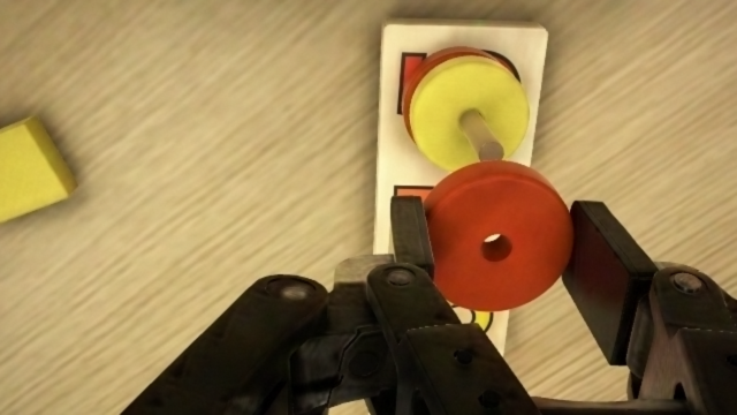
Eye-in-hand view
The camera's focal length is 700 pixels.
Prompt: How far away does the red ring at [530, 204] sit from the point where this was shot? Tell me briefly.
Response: 15.8 cm from the camera.

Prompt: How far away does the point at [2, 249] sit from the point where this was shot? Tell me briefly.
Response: 26.8 cm from the camera.

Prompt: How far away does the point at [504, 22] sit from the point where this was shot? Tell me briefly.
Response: 23.2 cm from the camera.

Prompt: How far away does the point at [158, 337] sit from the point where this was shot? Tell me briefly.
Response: 28.7 cm from the camera.

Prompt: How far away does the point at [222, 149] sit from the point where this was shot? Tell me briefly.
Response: 25.3 cm from the camera.

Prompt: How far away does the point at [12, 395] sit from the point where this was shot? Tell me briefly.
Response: 29.8 cm from the camera.

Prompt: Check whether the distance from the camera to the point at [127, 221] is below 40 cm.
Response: Yes

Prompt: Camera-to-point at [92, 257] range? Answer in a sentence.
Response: It's about 27.1 cm away.

